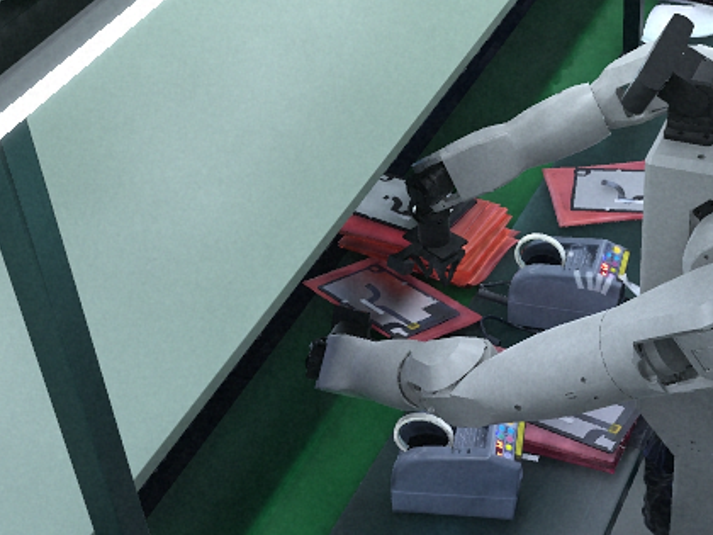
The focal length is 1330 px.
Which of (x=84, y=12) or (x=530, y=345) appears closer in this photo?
(x=84, y=12)

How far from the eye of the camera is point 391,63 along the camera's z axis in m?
2.21

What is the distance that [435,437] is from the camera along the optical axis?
2.06 meters

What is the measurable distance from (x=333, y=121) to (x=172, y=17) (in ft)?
1.66

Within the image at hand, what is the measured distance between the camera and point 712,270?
60.05 inches

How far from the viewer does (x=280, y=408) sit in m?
2.32

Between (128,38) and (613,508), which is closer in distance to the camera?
(613,508)

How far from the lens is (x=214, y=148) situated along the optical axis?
2053 millimetres

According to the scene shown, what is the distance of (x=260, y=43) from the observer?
7.575 feet

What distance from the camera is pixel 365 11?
2365 millimetres

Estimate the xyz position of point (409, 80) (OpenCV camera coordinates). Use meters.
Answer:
(0.087, -0.302, 2.156)

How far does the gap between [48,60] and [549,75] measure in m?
2.27

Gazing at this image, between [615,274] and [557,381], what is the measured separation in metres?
0.72

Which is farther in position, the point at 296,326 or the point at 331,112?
the point at 296,326

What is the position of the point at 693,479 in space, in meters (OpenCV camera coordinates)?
(0.477, 0.301, 1.880)

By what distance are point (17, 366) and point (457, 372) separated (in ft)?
1.88

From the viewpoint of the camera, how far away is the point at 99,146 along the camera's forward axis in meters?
2.09
